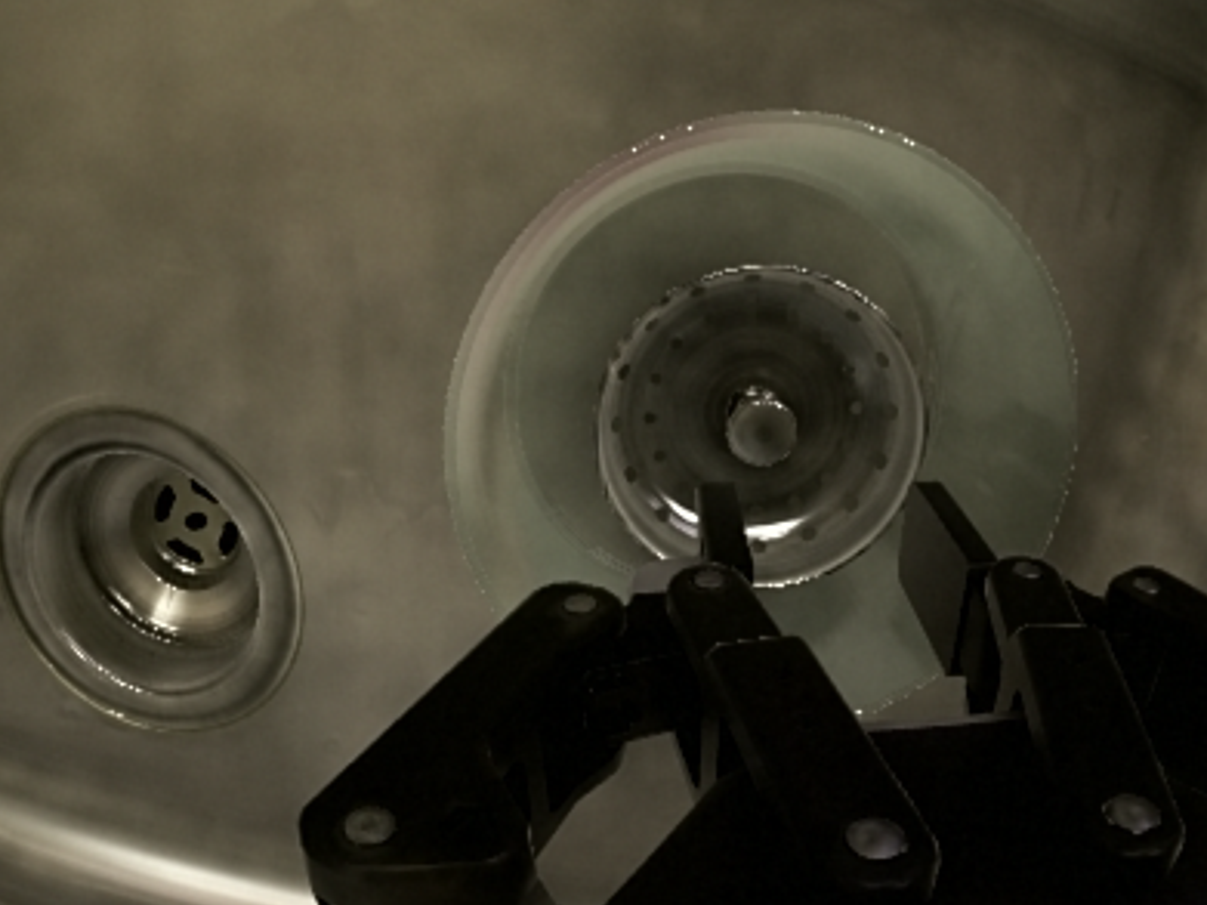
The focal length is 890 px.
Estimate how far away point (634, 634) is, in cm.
12.2
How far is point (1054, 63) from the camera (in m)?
0.238
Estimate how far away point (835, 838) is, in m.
0.071
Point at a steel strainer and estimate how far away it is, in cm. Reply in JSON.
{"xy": [751, 409], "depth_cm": 20.8}
